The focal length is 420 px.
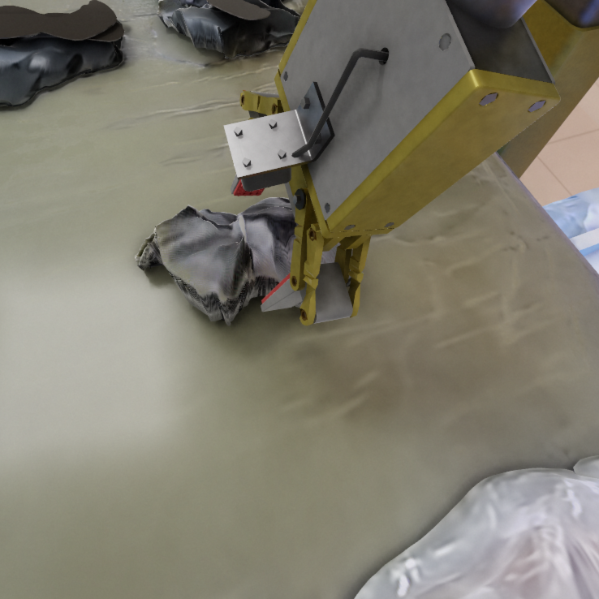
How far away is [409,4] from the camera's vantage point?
0.427 ft

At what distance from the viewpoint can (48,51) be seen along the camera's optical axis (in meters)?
0.432

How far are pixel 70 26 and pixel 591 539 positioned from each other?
60.6 cm

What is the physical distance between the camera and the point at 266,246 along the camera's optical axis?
308 millimetres

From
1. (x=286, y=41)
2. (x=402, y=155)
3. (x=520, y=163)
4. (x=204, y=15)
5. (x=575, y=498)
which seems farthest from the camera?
(x=520, y=163)

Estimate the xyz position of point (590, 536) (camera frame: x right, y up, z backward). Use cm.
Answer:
(15.8, -12.8, -22.9)

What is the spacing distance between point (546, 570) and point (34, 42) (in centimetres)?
60.1

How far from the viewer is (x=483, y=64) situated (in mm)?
118

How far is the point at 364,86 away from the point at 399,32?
0.072 feet

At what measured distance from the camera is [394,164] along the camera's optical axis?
146mm

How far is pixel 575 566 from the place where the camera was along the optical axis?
0.672 feet

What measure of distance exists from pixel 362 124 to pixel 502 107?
0.162ft

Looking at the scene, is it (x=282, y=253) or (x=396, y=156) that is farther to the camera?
(x=282, y=253)

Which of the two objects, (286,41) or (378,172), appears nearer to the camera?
(378,172)

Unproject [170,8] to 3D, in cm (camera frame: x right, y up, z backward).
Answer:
(-15.1, 34.2, -49.5)

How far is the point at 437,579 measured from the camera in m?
0.243

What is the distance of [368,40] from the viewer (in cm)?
14.8

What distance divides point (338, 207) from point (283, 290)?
8.7 cm

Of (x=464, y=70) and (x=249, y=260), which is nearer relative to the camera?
(x=464, y=70)

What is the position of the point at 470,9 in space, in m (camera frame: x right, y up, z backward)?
(0.050, 0.085, -0.123)

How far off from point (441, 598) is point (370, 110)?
0.244m

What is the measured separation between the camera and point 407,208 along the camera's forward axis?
18.4cm

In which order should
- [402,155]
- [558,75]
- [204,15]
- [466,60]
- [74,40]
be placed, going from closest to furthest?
[466,60] < [402,155] < [74,40] < [204,15] < [558,75]
